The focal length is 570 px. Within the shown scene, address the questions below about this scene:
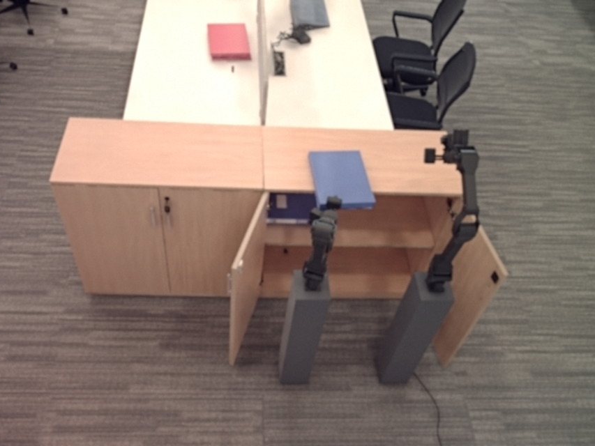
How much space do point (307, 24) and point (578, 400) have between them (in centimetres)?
256.2

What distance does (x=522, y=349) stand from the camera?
10.158 feet

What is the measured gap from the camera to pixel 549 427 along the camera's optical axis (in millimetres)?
2829

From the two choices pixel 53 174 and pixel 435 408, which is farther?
pixel 435 408

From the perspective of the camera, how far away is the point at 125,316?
2.96m

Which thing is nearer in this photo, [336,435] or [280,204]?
[336,435]

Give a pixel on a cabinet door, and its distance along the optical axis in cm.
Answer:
(246, 285), 254.8 cm

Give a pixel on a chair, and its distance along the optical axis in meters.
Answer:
(448, 85), 3.496 meters

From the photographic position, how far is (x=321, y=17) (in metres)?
3.61

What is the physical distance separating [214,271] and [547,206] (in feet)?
7.50

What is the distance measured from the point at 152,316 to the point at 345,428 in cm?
112.9

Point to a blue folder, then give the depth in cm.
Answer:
[330,171], 249.6 cm

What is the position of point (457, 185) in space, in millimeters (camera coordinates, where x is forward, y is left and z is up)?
(2574, -708, 166)

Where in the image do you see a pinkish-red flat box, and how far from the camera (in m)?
(230,40), 3.293 m

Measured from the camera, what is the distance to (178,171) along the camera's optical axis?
8.055 ft

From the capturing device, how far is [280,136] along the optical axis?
105.02 inches

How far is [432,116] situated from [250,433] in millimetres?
2243

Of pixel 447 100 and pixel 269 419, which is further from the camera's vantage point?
pixel 447 100

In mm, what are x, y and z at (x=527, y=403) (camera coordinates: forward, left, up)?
(2899, -1144, -897)

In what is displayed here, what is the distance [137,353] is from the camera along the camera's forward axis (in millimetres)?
2836

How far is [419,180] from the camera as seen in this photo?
257.0 centimetres
